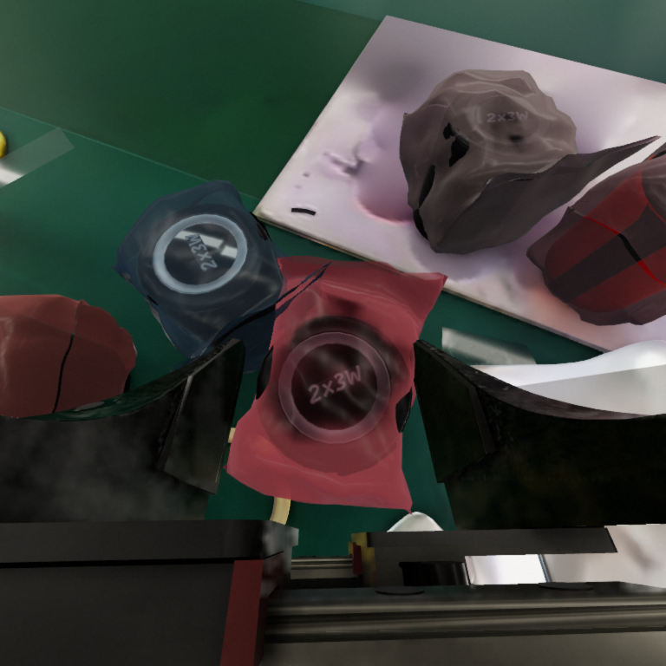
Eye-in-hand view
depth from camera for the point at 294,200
30.0 centimetres
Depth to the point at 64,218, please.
30.4 centimetres
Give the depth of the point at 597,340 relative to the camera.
24.8 centimetres
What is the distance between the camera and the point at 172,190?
31.5 centimetres
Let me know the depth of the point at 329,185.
30.6 centimetres
